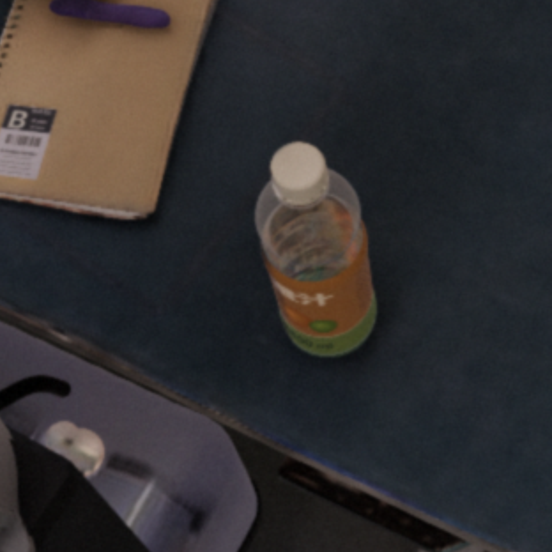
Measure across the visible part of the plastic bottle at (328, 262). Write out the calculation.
Actual size: about 5.8 cm
Endpoints: (270, 275), (367, 255)
Apparent size = sqrt((367 - 270)^2 + (275 - 255)^2) = 99 px
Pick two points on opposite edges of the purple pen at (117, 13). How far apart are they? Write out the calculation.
Actual size: about 6.3 cm
Endpoints: (86, 9), (169, 20)
Apparent size = sqrt((169 - 86)^2 + (20 - 9)^2) = 84 px
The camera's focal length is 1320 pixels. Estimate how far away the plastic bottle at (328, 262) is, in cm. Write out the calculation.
Distance from the camera = focal length * actual size / apparent size = 1320 * 5.8 / 99 = 77.3 cm
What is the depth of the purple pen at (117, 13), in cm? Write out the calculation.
Distance from the camera = focal length * actual size / apparent size = 1320 * 6.3 / 84 = 99.0 cm
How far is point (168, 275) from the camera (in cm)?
91.7
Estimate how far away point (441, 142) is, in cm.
95.4
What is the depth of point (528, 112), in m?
0.962
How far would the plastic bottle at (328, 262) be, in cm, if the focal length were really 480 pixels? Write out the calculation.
Distance from the camera = focal length * actual size / apparent size = 480 * 5.8 / 99 = 28.1 cm
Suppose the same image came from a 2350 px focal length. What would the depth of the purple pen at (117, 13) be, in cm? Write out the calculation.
Distance from the camera = focal length * actual size / apparent size = 2350 * 6.3 / 84 = 176.2 cm
